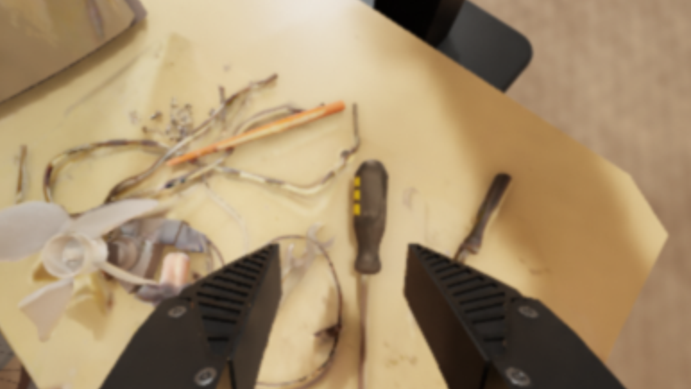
- Is the fan motor near (45, 232) within a radius of 4.8 inches around the gripper fingertips?
- No
- how much do we shift the wrist sideways to center the fingers on the orange stick near (276, 128)
- 2.2 inches left
- how much further forward from fingertips to the orange stick near (276, 128)
- Approx. 6.1 inches
- From what the wrist cam shows, up or down to be dead-on the orange stick near (276, 128)?
- Up
